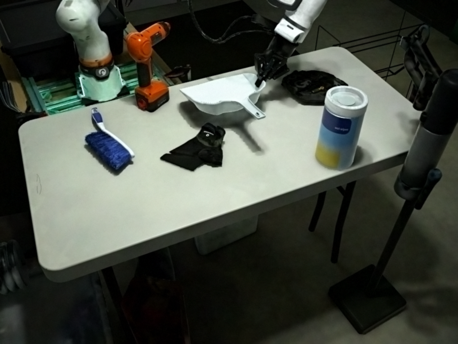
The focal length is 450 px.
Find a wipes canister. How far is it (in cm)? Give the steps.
Pixel: (340, 141)
Edges: (318, 134), (357, 143)
Size in the image = √((357 - 318)² + (143 - 134)²) = 40 px
Physical size ≈ 10.7 cm
Depth = focal length × physical size / size in the image = 450 × 10.7 / 40 = 120.4 cm
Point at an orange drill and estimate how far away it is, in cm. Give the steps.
Pixel: (147, 93)
Edges: (147, 111), (148, 27)
Size in the image = √((148 - 147)² + (111 - 27)²) = 84 px
Physical size ≈ 26.2 cm
Depth = focal length × physical size / size in the image = 450 × 26.2 / 84 = 140.4 cm
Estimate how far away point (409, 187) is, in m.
1.289
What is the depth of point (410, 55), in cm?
117.7
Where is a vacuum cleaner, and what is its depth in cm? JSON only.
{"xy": [366, 286], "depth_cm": 192.2}
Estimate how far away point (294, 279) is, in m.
2.015
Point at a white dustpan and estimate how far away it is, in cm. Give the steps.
Pixel: (231, 89)
Edges: (185, 96), (258, 96)
Size in the image = 258 - 185 = 73 px
Physical size ≈ 22.9 cm
Depth = focal length × physical size / size in the image = 450 × 22.9 / 73 = 141.2 cm
